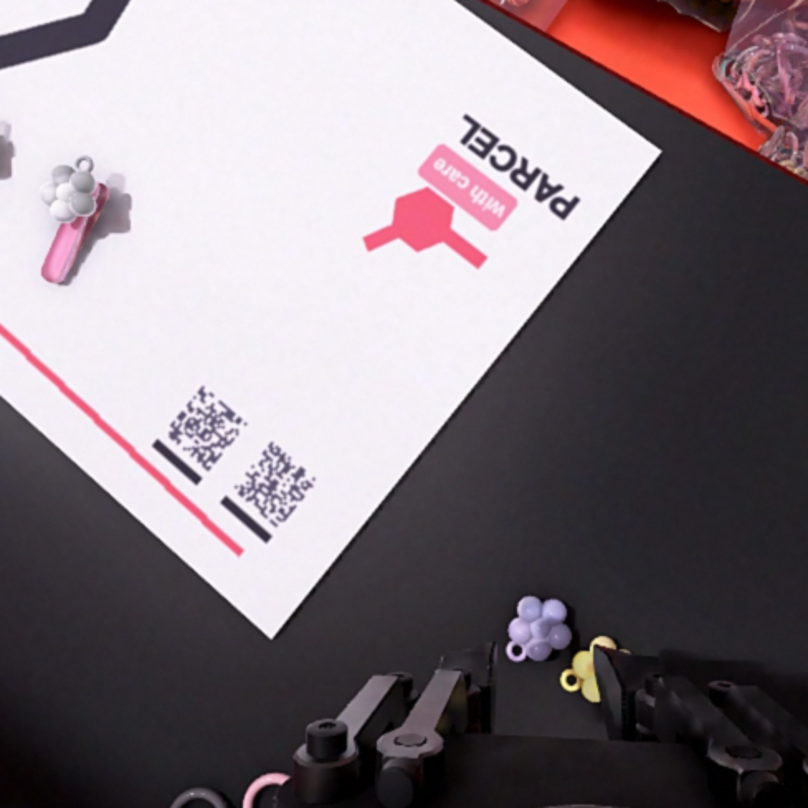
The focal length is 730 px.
Could you tell me how far to the left or right the hair clip at (63,260) is from the fingers? (in cm) Roughly is fine. Reply in plain English.
=> Approximately 19 centimeters to the left.
Along the viewing direction, how far away is the flower charm at (546,620)? (in cm) Roughly is fine. Reply in plain English.
=> The depth is 26 centimeters.
How far up or down in the gripper frame must the TCP shift to be aligned with the hair clip at (63,260)? (in cm) Roughly is fine. Reply in plain English.
=> You need 13 centimeters up.
Please state the horizontal and vertical adjustment that aligns the gripper's axis with the spot at pixel (7,795). (in cm) Roughly is fine. Reply in plain English.
=> You'd go 20 centimeters to the left and 7 centimeters down.
Can you tell how far the hair clip at (63,260) is from the camera? (in cm) Roughly is fine. Reply in plain English.
=> Around 29 centimeters.
